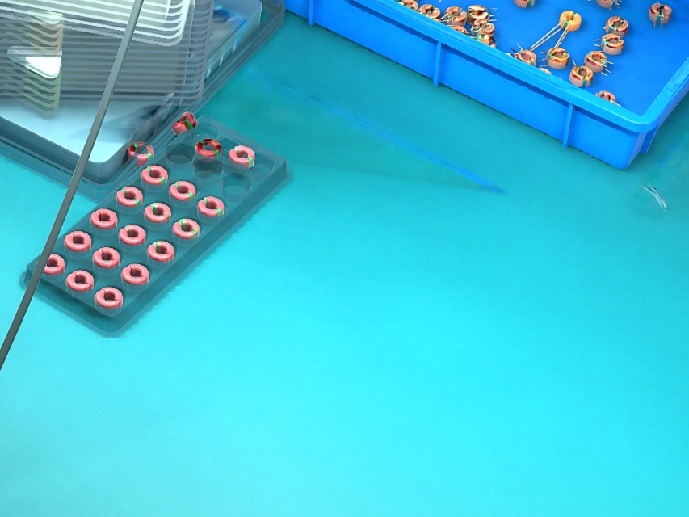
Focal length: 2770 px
Is the spot at pixel (607, 125) less than 2 meters from the camera? Yes or no?
Answer: no
Compared with the copper coil near (568, 23), is the dark grey cable near (61, 219) farther from the camera? Yes or no?
Answer: no
I want to know how far the spot at pixel (543, 97) is from the camera. (in meters) Answer in a sentence.
Answer: The depth is 2.57 meters.
Distance of the dark grey cable near (61, 219) relative to the copper coil near (568, 23) in meters? Tell me briefly.
Answer: Somewhere around 0.67 meters.
